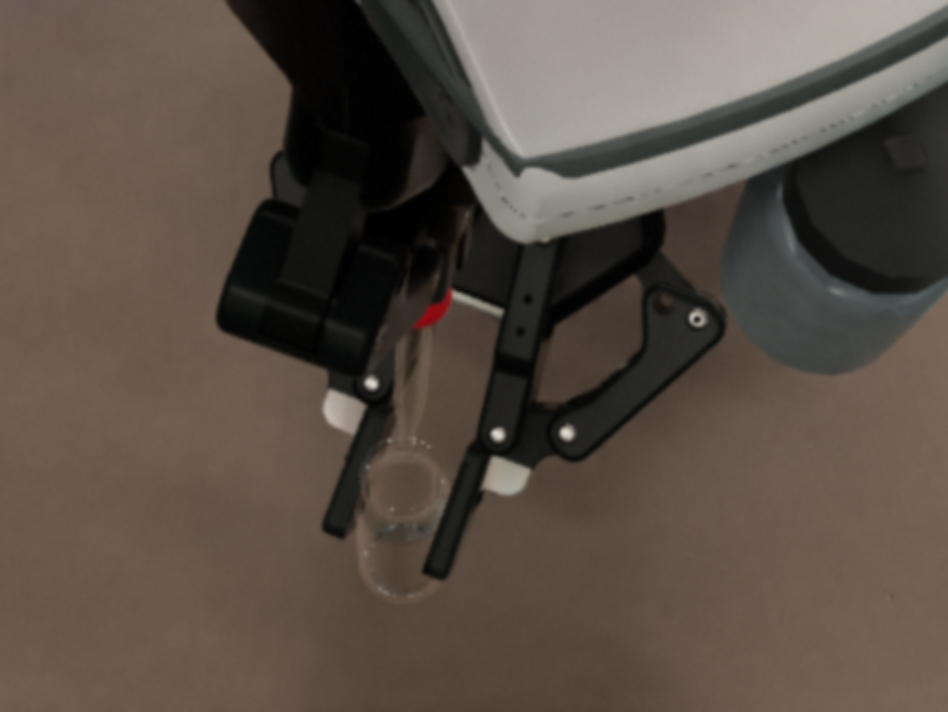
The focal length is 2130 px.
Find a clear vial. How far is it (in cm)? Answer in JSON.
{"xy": [418, 499], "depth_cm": 62.5}
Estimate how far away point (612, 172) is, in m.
0.242
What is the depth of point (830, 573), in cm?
68.1
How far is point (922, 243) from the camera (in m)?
0.273
